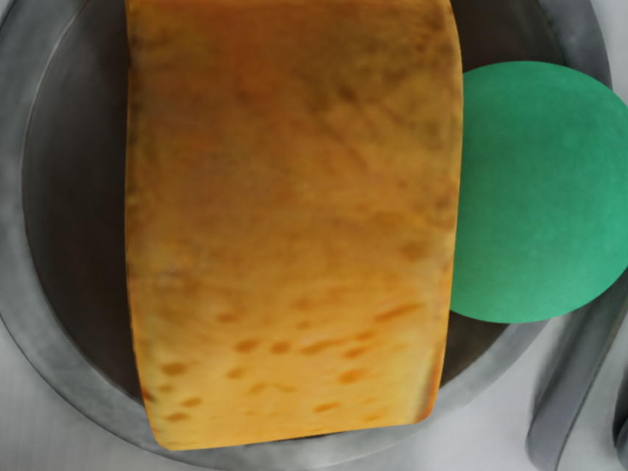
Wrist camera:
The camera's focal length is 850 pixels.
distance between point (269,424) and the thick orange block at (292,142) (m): 0.058
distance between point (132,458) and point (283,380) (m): 0.088
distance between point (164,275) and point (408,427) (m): 0.127
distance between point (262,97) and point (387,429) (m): 0.132
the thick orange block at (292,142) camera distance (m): 0.142
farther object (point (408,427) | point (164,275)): point (408,427)
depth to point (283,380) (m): 0.155
